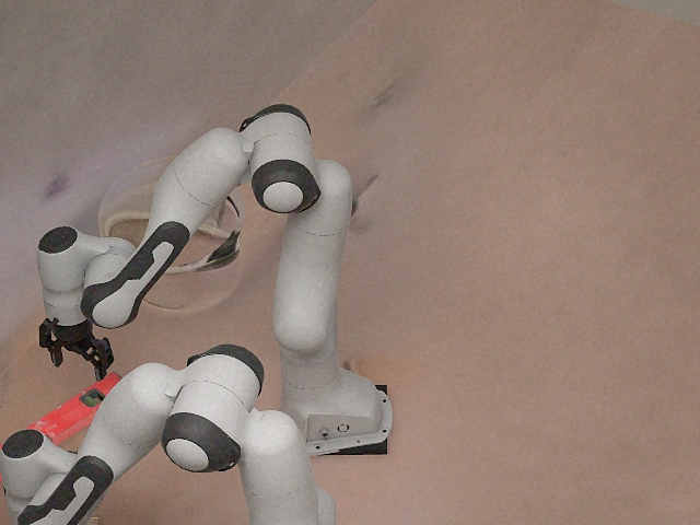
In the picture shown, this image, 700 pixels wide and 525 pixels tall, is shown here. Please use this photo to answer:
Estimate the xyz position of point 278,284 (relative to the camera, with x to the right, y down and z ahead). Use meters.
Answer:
(-0.128, 0.040, 3.578)

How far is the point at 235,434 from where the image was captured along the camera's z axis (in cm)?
296.9

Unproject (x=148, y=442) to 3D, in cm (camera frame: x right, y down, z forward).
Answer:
(-30.9, 27.5, 306.9)

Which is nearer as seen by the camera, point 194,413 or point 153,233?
point 194,413

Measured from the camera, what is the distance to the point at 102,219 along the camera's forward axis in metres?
4.05

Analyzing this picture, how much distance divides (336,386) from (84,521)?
69.5 centimetres

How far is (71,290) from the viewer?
3.57m

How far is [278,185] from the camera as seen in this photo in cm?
333.7

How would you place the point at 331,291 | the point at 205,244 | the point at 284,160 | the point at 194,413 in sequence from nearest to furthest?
the point at 194,413
the point at 284,160
the point at 331,291
the point at 205,244

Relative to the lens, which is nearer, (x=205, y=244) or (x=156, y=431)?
(x=156, y=431)

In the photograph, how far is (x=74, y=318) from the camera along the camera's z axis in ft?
11.85

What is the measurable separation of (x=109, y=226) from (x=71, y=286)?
549mm

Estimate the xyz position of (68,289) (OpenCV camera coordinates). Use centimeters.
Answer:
(-50.0, 4.8, 356.1)

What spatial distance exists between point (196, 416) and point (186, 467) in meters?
0.08

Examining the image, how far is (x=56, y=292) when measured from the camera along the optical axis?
11.706ft

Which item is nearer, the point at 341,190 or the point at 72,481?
the point at 72,481

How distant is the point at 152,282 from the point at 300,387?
1.372ft

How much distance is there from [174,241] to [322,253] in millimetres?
266

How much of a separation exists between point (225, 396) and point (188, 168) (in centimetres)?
56.1

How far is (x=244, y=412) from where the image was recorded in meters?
3.00

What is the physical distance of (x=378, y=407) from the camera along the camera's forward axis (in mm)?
3833

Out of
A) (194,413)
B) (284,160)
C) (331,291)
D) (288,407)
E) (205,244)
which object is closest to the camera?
(194,413)

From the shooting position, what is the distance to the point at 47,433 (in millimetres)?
3853
